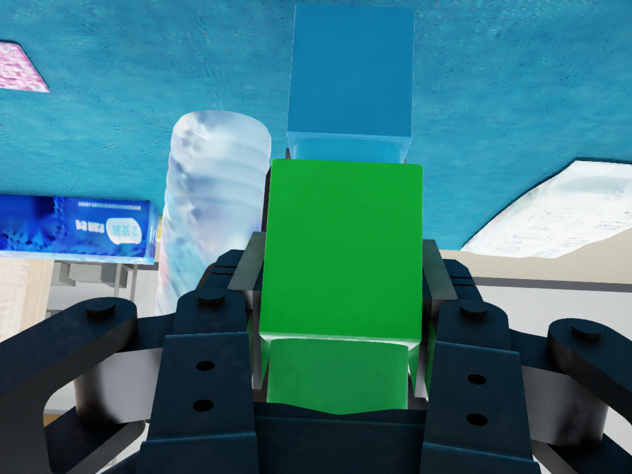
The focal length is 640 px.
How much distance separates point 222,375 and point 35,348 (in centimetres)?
3.4

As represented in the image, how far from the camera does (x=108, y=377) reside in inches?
4.26

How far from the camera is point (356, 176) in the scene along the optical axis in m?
0.127

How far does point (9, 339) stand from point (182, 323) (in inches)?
1.05

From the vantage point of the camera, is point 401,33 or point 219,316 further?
point 401,33

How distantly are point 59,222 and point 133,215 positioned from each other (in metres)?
0.071

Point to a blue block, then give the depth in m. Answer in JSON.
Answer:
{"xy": [332, 87], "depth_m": 0.158}

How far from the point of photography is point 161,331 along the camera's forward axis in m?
0.114

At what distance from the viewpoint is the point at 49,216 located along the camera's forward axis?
62.0cm

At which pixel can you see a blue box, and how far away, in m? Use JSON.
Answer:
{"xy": [128, 236], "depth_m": 0.616}

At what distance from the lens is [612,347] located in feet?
0.338

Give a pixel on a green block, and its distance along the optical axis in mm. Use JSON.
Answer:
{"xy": [373, 244], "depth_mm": 123}

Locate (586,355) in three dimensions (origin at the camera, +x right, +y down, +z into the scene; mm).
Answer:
(43, 19, 100)

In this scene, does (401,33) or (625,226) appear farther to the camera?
(625,226)

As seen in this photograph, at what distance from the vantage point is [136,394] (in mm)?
111

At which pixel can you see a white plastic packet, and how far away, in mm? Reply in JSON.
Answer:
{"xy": [605, 212], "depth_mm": 518}

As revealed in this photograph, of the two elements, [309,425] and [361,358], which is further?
[361,358]

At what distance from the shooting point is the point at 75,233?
0.617 metres

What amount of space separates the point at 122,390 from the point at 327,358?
3.7 centimetres

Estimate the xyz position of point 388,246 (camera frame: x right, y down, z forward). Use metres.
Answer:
(0.014, 0.002, 0.123)

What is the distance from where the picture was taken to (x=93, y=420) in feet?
0.364
